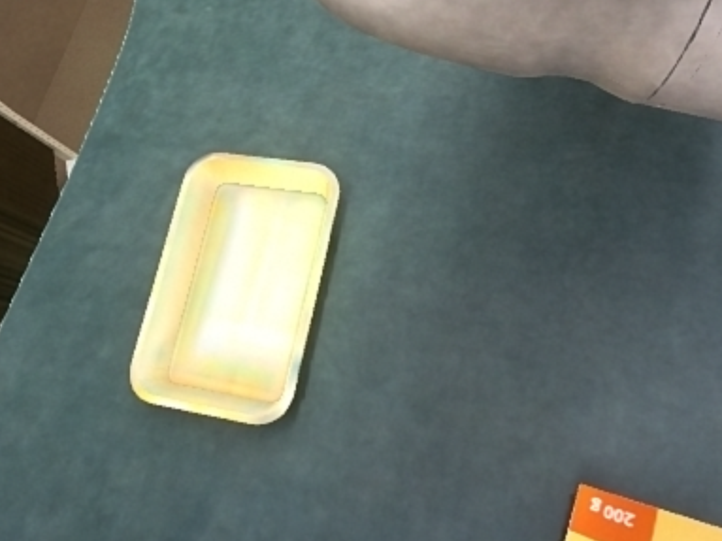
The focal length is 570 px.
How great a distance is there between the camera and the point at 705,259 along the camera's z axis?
14.86 inches

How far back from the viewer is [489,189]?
425 mm

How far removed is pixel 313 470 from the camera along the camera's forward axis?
0.398m

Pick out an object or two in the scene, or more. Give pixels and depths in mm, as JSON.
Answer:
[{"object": "pale yellow tray", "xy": [227, 327], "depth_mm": 439}]

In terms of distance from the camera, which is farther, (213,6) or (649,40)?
(213,6)

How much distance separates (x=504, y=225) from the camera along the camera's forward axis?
0.415 m

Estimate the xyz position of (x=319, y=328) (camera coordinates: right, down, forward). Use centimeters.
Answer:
(-3.0, 4.3, 42.5)

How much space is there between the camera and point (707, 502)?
340 mm

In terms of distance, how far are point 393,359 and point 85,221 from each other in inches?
11.17

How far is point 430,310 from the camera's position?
410 mm

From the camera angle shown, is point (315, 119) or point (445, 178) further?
point (315, 119)

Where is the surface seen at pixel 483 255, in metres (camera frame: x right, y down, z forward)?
(0.089, -0.011, 0.412)

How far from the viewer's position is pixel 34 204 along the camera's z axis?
1.041 m

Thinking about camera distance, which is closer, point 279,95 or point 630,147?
point 630,147

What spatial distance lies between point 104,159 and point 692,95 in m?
0.464

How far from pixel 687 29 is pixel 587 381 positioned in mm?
266

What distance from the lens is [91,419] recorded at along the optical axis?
44.4 centimetres

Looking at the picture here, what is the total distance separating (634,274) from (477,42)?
265 millimetres
